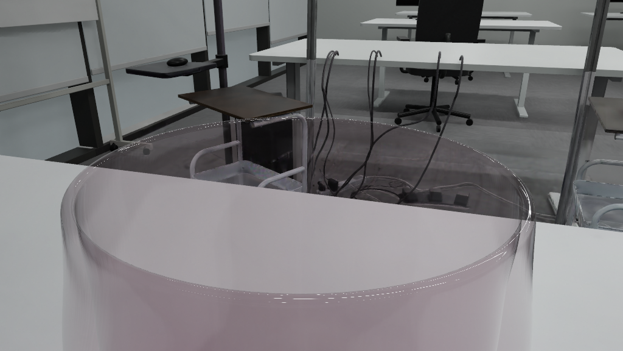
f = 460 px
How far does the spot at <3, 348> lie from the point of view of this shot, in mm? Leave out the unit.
367

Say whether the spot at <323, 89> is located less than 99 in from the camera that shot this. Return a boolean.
True

